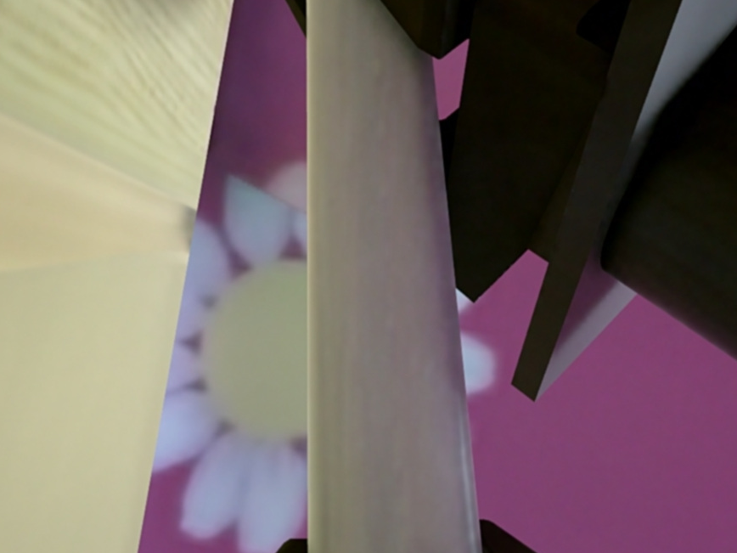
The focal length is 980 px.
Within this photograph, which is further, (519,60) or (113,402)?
(113,402)

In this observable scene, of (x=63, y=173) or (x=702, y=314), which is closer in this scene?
(x=702, y=314)

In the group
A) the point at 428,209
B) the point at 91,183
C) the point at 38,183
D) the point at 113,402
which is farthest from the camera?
the point at 113,402

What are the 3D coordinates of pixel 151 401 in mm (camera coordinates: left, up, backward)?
(102, -59, -453)

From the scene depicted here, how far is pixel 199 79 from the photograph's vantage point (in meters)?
0.45

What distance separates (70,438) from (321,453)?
265 millimetres

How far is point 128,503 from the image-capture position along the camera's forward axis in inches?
17.41

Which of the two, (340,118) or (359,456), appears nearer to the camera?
(359,456)

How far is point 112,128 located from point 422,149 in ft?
0.77

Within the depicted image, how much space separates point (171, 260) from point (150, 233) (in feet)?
0.13

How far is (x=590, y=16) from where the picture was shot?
0.13m

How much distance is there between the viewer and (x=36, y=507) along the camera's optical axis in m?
0.33

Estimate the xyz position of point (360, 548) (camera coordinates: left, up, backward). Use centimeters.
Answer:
(0.1, -2.9, -10.3)

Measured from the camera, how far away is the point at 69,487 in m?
0.36

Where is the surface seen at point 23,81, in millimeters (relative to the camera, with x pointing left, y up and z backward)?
(96, 54, -271)

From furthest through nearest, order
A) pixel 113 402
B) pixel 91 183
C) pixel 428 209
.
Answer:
1. pixel 113 402
2. pixel 91 183
3. pixel 428 209

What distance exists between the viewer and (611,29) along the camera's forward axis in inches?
5.10

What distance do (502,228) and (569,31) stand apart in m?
0.05

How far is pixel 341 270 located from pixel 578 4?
4.5 centimetres

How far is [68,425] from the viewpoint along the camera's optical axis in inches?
13.71

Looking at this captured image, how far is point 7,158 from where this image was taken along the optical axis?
26.8 centimetres

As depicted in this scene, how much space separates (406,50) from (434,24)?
0.01 meters

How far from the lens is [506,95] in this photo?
0.14 meters
